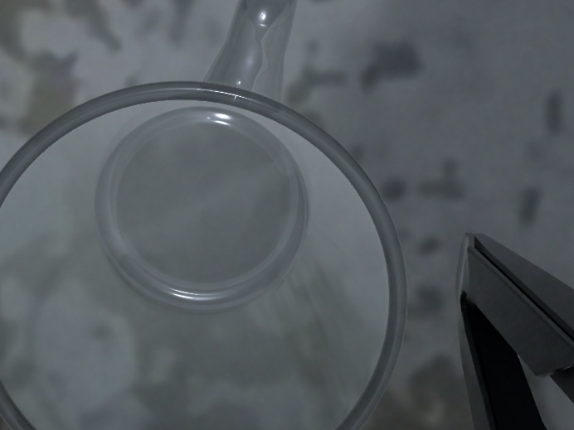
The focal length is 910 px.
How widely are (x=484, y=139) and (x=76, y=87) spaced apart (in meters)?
0.10

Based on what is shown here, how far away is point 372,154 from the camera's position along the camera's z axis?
0.23 metres

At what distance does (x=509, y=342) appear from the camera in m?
0.14

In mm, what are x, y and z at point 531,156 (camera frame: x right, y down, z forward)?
(62, -15, 236)

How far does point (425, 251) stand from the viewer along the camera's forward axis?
0.786ft

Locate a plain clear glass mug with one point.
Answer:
(193, 347)

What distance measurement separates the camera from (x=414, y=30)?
227 millimetres

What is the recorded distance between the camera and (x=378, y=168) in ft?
0.77

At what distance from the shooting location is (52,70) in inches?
8.83

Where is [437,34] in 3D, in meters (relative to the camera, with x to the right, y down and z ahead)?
(0.037, -0.045, 0.228)

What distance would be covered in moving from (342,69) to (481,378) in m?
0.10

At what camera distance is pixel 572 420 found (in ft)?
0.83

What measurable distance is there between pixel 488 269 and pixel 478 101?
0.09 meters

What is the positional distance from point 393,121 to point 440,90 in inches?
0.54

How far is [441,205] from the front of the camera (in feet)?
0.78
